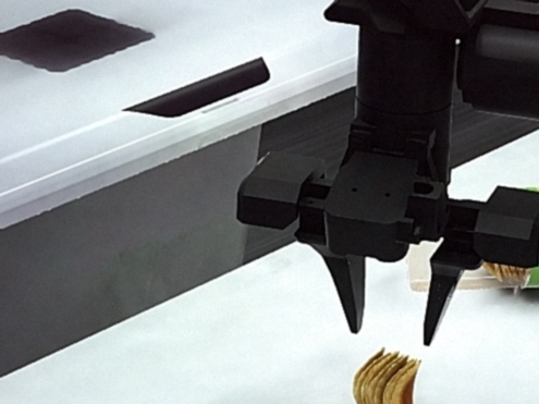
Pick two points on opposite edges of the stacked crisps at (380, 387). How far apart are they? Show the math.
True span ~ 3.9 cm
Edges: (353, 385), (413, 390)
Span in the image = sqrt((413 - 353)**2 + (390 - 385)**2) = 60 px
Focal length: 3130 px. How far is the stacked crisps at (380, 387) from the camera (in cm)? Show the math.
Distance = focal length * true span / span in the image = 3130 * 3.9 / 60 = 203.4 cm
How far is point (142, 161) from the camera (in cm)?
210.7
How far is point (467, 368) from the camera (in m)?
2.005
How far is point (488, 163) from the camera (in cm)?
231.8
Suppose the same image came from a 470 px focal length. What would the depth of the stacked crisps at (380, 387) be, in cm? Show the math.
Distance = focal length * true span / span in the image = 470 * 3.9 / 60 = 30.6 cm
